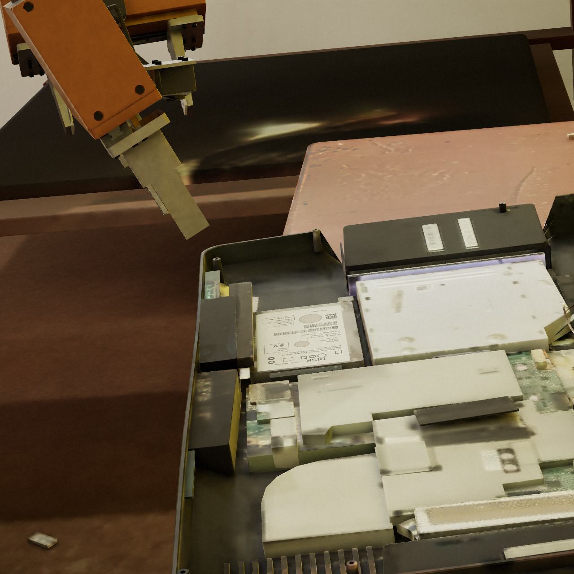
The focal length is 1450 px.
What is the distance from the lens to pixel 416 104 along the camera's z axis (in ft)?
7.385

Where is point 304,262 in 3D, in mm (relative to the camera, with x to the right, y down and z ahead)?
(13, -18, 1061)

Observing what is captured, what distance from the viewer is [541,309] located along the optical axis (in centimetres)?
91.4

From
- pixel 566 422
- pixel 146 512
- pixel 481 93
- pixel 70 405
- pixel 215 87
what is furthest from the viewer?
pixel 215 87

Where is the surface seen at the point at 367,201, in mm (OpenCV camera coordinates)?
(68, -73, 1235)

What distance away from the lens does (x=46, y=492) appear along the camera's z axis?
71.95 inches

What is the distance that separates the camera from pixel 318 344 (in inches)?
35.84

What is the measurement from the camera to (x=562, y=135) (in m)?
1.353

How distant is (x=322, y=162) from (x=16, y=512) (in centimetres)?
69.0

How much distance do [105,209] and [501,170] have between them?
82.3 centimetres

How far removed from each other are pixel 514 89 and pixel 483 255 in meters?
1.312

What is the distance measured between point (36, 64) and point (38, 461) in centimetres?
89.4

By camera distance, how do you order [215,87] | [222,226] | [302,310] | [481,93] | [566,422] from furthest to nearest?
[222,226]
[215,87]
[481,93]
[302,310]
[566,422]

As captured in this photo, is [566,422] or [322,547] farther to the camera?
[566,422]

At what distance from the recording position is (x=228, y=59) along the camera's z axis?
2783 millimetres

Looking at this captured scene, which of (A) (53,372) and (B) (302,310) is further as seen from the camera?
(A) (53,372)

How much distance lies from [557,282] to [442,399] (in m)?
0.200

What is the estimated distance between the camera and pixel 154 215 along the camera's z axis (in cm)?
196.4

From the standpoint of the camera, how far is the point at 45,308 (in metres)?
2.433

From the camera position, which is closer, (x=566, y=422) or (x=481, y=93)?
(x=566, y=422)

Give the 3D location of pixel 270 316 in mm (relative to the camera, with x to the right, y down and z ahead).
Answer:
(-11, 20, 962)

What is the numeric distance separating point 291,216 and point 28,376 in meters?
1.050

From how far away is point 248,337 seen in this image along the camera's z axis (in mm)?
901
